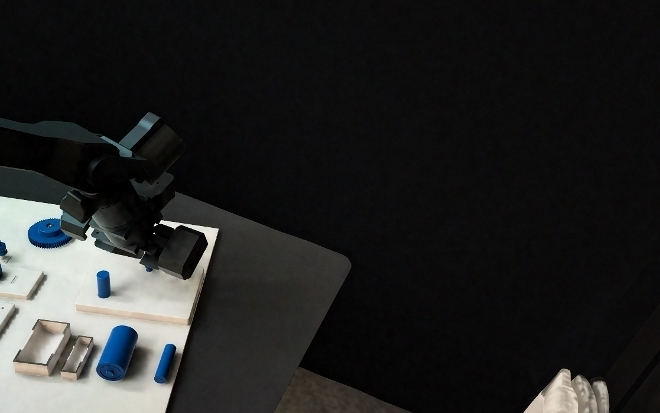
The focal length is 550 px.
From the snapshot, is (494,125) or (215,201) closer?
(494,125)

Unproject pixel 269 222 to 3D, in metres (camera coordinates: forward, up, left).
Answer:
(1.501, -0.044, 0.167)

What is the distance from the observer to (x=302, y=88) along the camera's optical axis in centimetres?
122.6

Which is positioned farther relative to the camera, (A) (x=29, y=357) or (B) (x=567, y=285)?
(B) (x=567, y=285)

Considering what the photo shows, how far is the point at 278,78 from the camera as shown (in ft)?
4.040

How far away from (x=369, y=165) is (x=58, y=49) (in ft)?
2.830

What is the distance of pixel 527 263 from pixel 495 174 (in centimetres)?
25.5

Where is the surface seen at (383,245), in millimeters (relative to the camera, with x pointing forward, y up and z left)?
(1416, -101, -138)

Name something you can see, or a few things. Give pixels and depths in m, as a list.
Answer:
- thin blue rod [166,361]: 0.669 m
- large blue cylinder [111,368]: 0.638 m

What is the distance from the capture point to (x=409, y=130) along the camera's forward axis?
1.200 metres

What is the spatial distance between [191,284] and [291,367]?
18.7 centimetres

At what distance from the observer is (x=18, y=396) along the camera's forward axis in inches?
24.16

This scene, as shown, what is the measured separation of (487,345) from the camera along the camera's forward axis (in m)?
1.479

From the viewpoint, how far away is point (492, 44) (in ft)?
3.344

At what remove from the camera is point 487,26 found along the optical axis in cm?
100.4

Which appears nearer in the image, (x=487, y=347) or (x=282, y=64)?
(x=282, y=64)

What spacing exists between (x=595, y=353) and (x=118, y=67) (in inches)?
53.61

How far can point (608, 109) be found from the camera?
3.346 ft
